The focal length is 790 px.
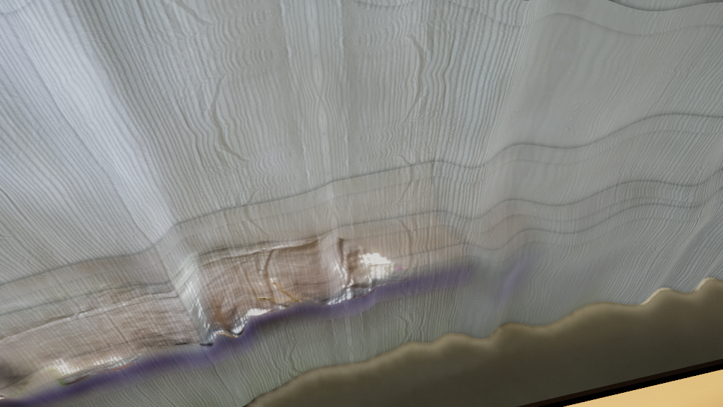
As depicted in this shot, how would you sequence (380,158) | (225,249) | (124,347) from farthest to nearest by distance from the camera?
(124,347) > (225,249) > (380,158)

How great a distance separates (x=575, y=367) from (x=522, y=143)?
0.904 metres

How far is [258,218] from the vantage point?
56.43 inches

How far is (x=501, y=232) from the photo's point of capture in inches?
65.32

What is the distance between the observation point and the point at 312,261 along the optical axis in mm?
1590

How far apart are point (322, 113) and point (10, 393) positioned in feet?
2.999

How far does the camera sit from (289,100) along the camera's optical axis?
1.135 metres

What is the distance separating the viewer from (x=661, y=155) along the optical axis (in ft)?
5.176

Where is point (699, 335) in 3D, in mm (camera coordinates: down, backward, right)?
(356, -2135, 913)

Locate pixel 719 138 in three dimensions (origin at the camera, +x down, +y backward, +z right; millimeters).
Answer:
(-126, -1524, 690)

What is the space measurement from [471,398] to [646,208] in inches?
27.04

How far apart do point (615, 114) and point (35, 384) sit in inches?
48.65

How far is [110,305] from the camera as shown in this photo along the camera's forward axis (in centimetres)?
148.8

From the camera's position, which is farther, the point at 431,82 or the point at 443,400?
the point at 443,400

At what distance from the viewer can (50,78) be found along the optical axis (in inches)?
35.04

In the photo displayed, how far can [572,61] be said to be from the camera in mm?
1192

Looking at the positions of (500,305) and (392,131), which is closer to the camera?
(392,131)

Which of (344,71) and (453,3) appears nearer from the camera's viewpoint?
(453,3)

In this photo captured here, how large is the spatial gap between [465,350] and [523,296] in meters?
0.241

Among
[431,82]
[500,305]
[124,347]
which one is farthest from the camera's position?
[500,305]

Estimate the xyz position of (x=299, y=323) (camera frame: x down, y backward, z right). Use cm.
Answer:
(27.8, -182.4, -14.3)

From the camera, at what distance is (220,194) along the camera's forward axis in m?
1.320

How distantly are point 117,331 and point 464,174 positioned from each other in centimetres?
74.8
